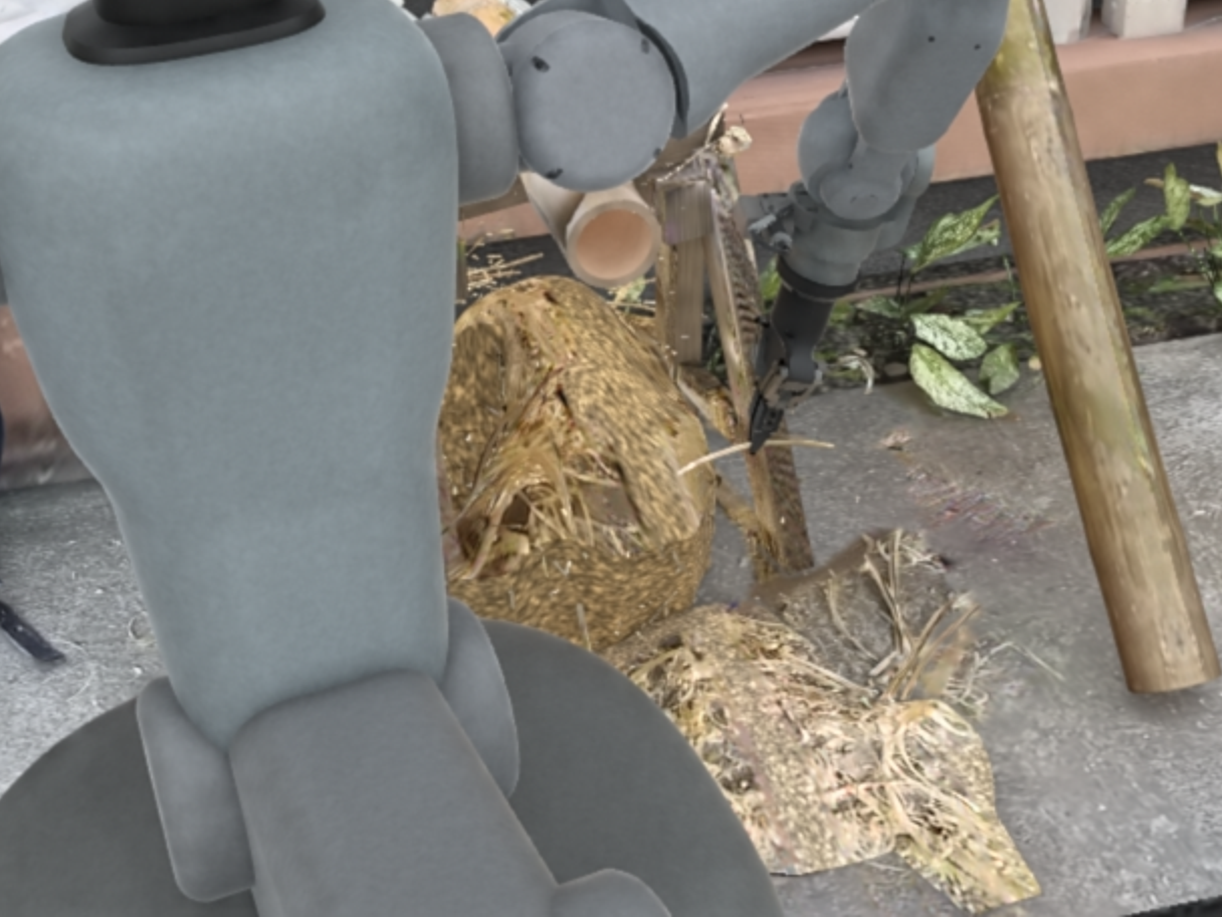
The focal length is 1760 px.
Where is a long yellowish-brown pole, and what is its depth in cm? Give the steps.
Location: (1118, 519)
Edge pixels: (1035, 342), (1123, 319)
Span in pixels = sqrt((1123 - 1035)^2 + (342 - 319)^2) = 91 px
Actual span ≈ 8.3 cm
Depth = focal length * actual span / span in pixels = 1760 * 8.3 / 91 = 160.5 cm
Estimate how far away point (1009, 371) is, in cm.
212.0
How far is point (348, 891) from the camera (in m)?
0.84
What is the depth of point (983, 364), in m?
2.13
